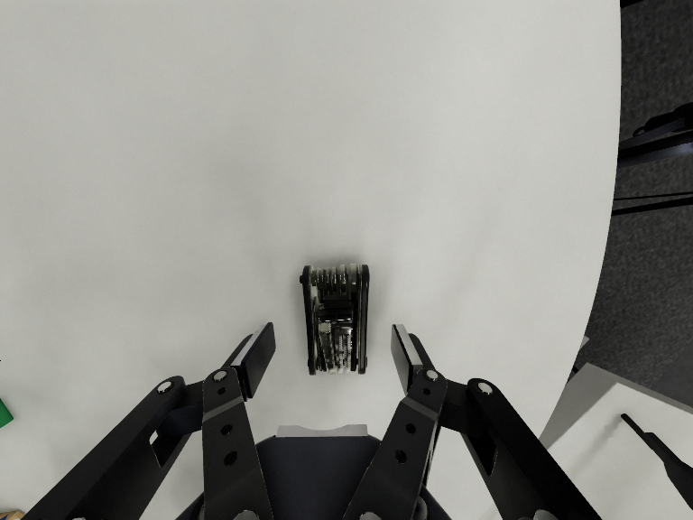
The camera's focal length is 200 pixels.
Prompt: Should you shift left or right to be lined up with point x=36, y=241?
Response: Left, no doubt.

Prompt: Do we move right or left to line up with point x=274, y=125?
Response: Left, that's it.

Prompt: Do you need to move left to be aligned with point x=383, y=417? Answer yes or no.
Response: No.

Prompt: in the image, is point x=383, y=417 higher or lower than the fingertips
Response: Point x=383, y=417 is lower in the image.

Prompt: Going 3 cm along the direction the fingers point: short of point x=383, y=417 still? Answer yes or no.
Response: No.

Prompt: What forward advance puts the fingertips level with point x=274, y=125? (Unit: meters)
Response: Roughly 0.017 m ahead of the tips.

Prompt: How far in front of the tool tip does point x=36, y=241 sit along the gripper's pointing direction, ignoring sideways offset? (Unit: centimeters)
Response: About 1.7 cm, forward only.

